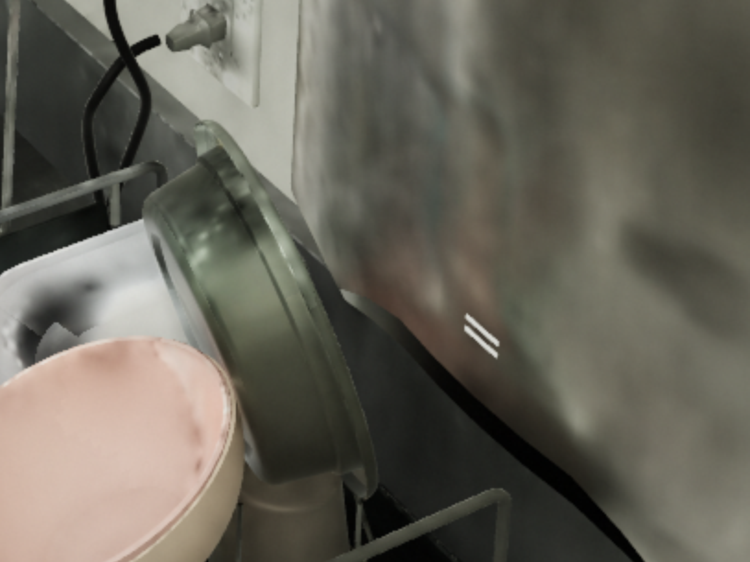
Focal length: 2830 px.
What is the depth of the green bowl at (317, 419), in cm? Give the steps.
Physical size ≈ 14.3 cm
Edges: (186, 169), (321, 473)
Size in the image = √((321 − 186)² + (473 − 169)²) = 333 px
Depth = focal length × physical size ÷ size in the image = 2830 × 14.3 ÷ 333 = 121.5 cm
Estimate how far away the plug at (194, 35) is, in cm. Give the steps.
Physical size ≈ 3.0 cm
Edges: (179, 51), (219, 12)
Size in the image = √((219 − 179)² + (51 − 12)²) = 56 px
Depth = focal length × physical size ÷ size in the image = 2830 × 3.0 ÷ 56 = 151.6 cm
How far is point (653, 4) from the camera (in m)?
0.831
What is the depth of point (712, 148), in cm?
83.5
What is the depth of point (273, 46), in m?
1.467
